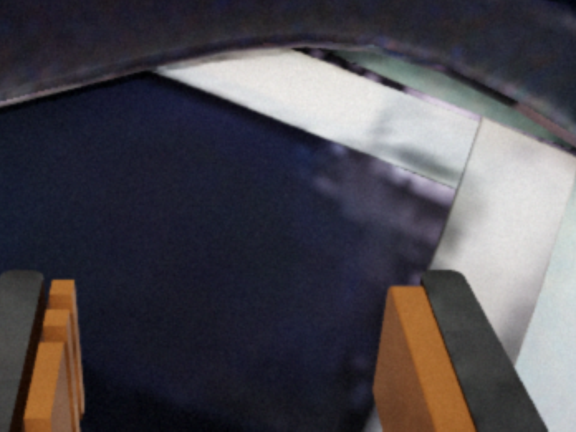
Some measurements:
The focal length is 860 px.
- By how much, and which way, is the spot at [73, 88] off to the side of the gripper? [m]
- 0.020 m to the left
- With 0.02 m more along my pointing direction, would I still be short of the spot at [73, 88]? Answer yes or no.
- yes
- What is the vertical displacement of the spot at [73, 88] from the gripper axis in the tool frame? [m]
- 0.005 m up
